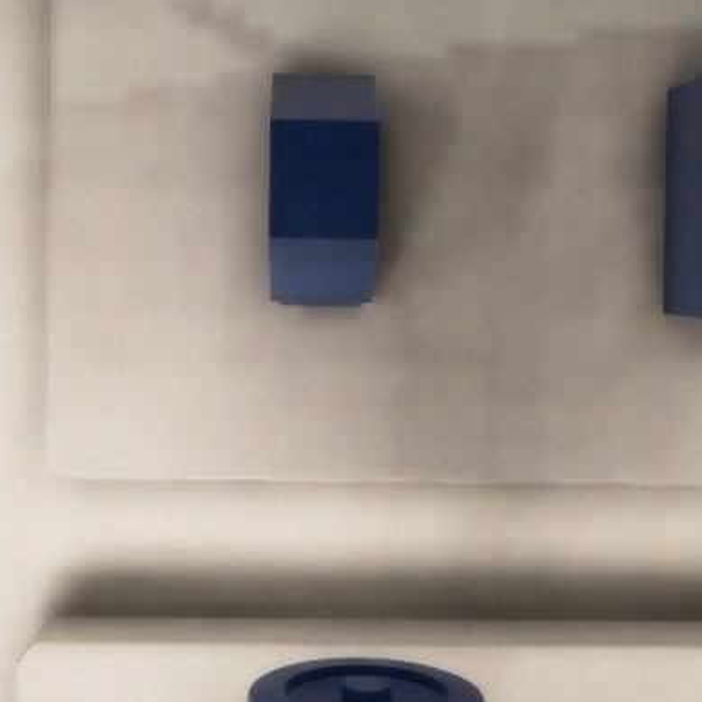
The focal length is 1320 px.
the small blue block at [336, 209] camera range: 0.10 meters
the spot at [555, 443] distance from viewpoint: 0.12 meters
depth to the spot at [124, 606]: 0.13 meters
